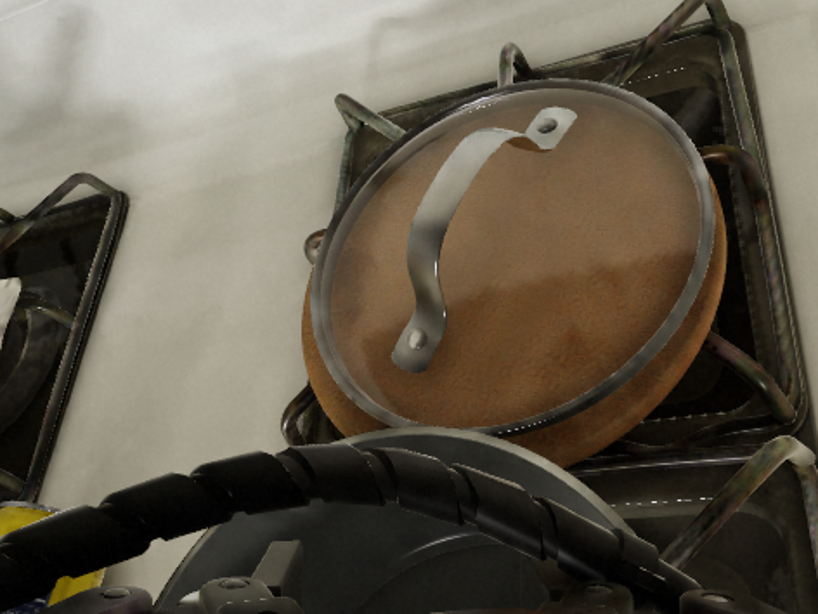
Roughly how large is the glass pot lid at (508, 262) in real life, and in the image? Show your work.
True size: about 16.5 cm
Edges: (334, 379), (691, 141)
Apparent size = sqrt((691 - 334)^2 + (379 - 141)^2) = 429 px
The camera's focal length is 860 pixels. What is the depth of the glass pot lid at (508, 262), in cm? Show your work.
Distance = focal length * true size / apparent size = 860 * 16.5 / 429 = 33.1 cm
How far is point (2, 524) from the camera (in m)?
0.388
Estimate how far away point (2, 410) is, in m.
0.554
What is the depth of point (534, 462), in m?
0.222
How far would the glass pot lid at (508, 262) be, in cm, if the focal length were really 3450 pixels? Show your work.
Distance = focal length * true size / apparent size = 3450 * 16.5 / 429 = 132.7 cm
